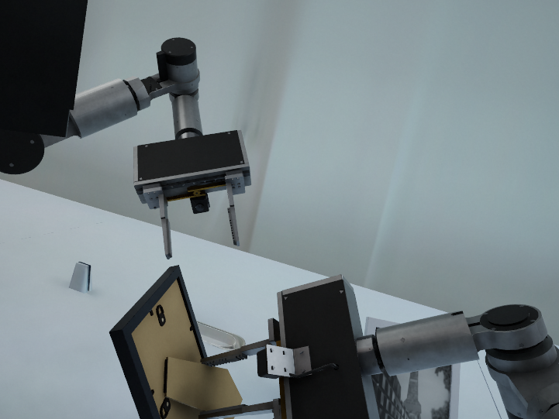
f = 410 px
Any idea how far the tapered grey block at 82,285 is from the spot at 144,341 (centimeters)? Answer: 59.6 centimetres
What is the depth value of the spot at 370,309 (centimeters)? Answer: 117.4 centimetres
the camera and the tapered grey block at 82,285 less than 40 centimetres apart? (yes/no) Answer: no
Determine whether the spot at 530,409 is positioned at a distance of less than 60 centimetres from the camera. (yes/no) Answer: yes
